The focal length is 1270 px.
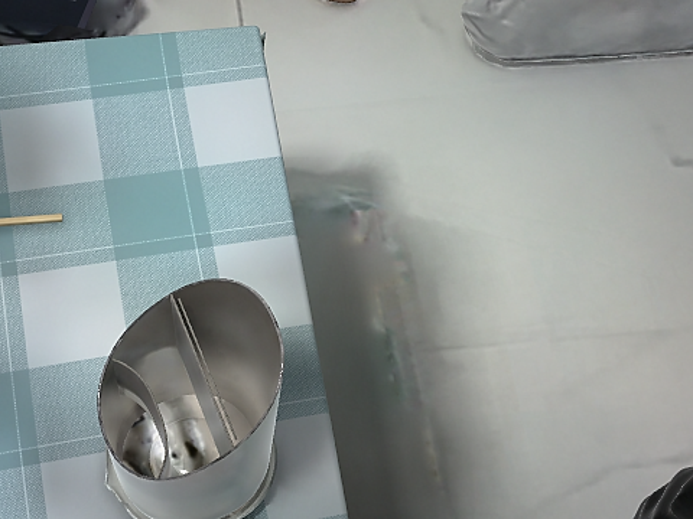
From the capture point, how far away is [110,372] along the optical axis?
83.8 cm

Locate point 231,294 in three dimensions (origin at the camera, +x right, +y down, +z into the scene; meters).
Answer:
(-0.073, 0.022, 0.806)

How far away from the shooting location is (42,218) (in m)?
0.99

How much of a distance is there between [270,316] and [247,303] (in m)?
0.03

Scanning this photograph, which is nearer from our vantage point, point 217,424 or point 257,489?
point 217,424

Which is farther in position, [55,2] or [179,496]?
[55,2]

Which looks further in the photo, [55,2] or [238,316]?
[55,2]

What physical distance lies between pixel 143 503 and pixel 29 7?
0.79 m

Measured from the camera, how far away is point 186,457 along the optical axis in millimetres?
898

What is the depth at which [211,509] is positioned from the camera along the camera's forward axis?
2.799 ft

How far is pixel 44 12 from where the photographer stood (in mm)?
1467

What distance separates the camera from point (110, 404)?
86.1cm

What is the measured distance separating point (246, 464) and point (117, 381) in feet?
0.37

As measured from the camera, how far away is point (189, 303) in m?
0.83

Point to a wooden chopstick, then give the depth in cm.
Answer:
(13, 219), 98.6 cm

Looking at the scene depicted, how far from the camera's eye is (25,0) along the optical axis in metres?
1.45

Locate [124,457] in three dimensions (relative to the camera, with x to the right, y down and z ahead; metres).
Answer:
(-0.157, 0.141, 0.907)
